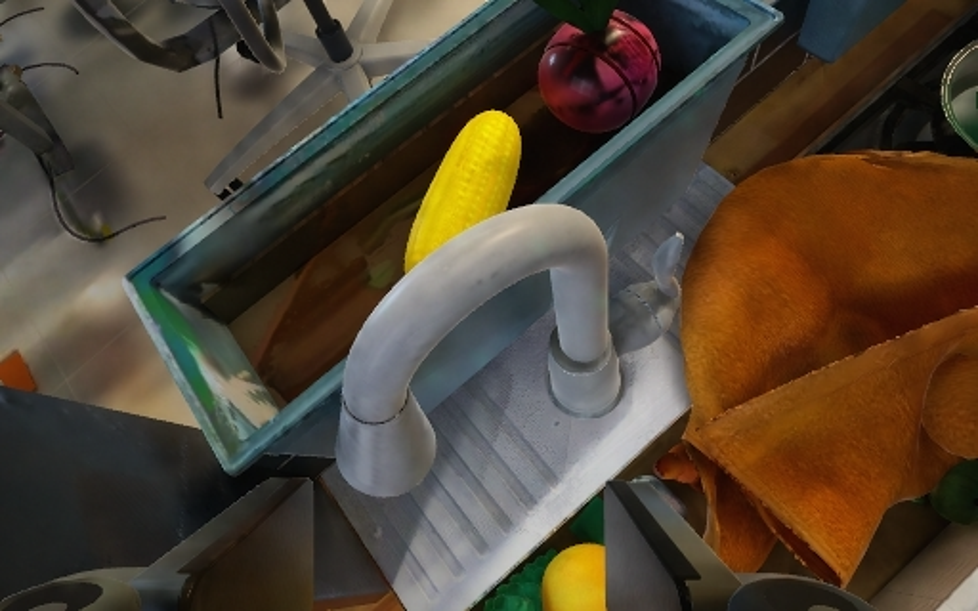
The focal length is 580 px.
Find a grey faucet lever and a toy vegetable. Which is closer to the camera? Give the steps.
Grey faucet lever: at (637, 321), depth ≈ 29.7 cm
Toy vegetable: at (577, 71), depth ≈ 23.2 cm
Comparison: 23.2 < 29.7
Closer to the camera: toy vegetable
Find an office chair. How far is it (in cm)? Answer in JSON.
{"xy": [253, 37], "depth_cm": 69.3}
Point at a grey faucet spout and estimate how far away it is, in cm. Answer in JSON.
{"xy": [425, 310], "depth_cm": 14.8}
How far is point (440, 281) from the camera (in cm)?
14.7
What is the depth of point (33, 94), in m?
1.453
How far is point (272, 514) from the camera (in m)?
0.073
